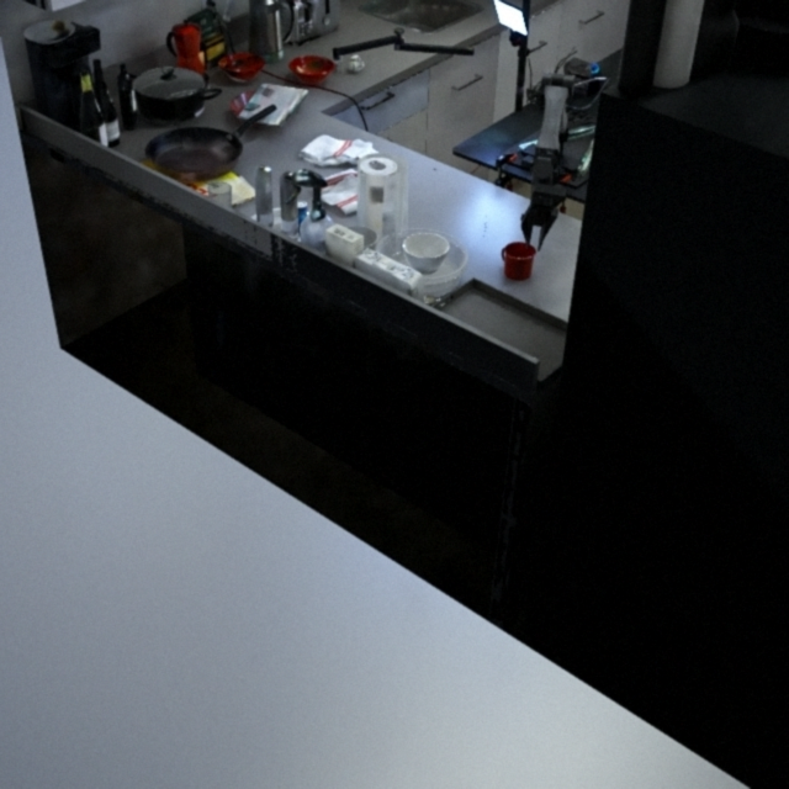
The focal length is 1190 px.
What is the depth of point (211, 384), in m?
4.447
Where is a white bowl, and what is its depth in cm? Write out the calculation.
Position in the image: (424, 259)
Opposite edges: (404, 253), (447, 253)
Apparent span = 447 - 404 = 43 px
True span ≈ 12.0 cm
Depth = focal length · true span / apparent span = 1190 · 12.0 / 43 = 332.1 cm
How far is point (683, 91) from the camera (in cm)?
243.6
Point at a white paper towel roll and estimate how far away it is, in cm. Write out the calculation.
Position in the image: (388, 197)
Opposite edges: (382, 151), (382, 237)
Apparent span = 237 - 151 = 86 px
True span ≈ 24.3 cm
Depth = focal length · true span / apparent span = 1190 · 24.3 / 86 = 336.2 cm
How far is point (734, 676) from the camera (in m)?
3.023
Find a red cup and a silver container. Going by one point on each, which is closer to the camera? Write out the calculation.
Red cup: pixel (523, 258), depth ≈ 333.5 cm
Silver container: pixel (261, 40), depth ≈ 441.7 cm
Depths: 333.5 < 441.7
Answer: red cup
